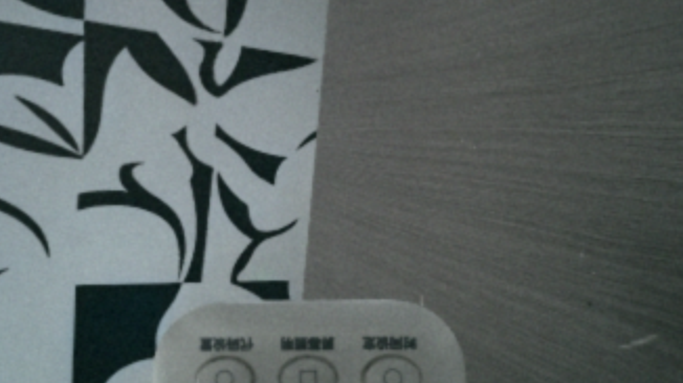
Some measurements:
1. Say which is nearer to the lens: the surface at (673,348) or the surface at (357,3).
That's the surface at (673,348).
2. For the surface at (671,72) and the surface at (459,178), whose distance to the camera is larger?
The farther one is the surface at (459,178).
3. Distance of the surface at (306,344) from camera < 10 centimetres? Yes or no?
yes
